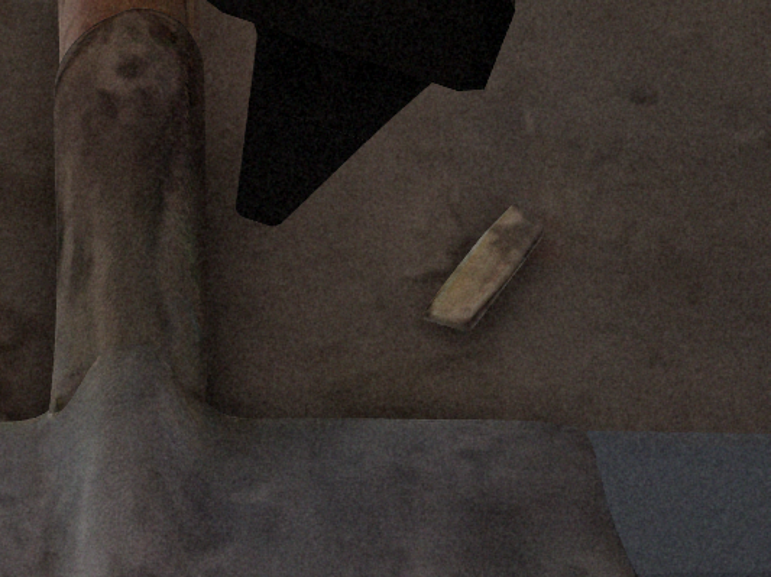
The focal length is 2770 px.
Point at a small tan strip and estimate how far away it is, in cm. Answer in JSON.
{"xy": [475, 275], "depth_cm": 75.7}
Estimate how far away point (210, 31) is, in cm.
84.2
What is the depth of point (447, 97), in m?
0.825
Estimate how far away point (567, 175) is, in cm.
80.1
